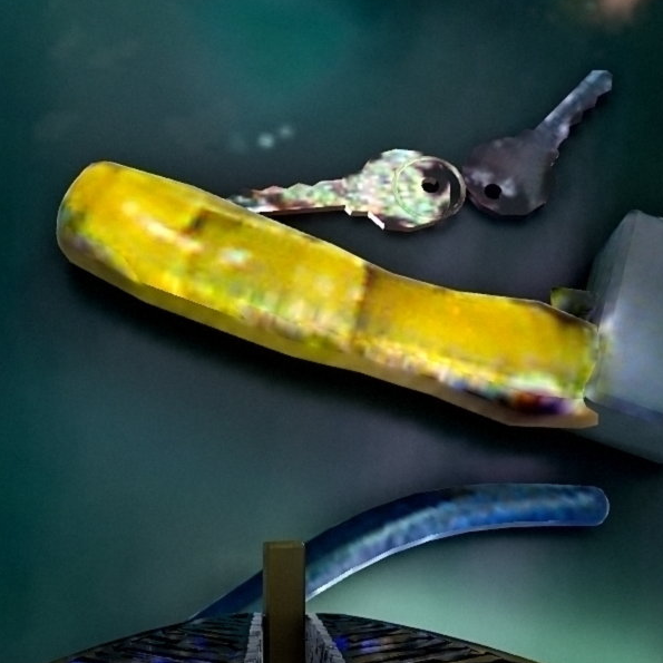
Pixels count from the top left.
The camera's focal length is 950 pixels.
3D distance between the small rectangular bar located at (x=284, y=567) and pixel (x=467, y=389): 7.3 centimetres
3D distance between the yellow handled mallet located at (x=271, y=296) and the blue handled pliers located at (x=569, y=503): 7.5 centimetres
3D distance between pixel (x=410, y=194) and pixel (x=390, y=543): 8.6 centimetres
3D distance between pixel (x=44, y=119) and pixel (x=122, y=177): 4.4 centimetres
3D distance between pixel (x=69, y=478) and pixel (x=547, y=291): 11.9 centimetres
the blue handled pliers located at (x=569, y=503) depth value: 20.0 centimetres
